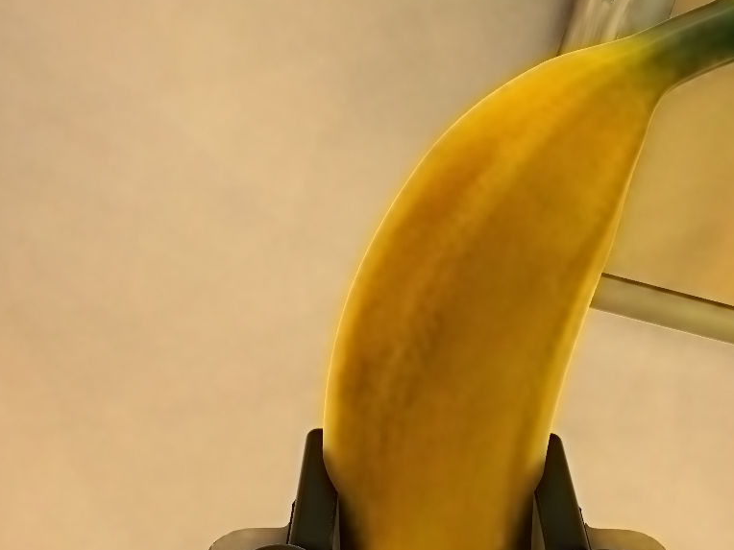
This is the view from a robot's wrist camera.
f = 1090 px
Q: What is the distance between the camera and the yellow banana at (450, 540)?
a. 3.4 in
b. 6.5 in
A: b
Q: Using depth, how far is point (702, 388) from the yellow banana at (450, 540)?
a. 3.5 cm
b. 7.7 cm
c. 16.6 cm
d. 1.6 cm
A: c
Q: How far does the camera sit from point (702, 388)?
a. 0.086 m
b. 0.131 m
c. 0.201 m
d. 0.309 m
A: d
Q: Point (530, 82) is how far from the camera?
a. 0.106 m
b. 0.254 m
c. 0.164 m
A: c
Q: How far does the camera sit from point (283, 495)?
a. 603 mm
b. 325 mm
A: b
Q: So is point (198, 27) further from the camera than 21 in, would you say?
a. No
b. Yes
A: a
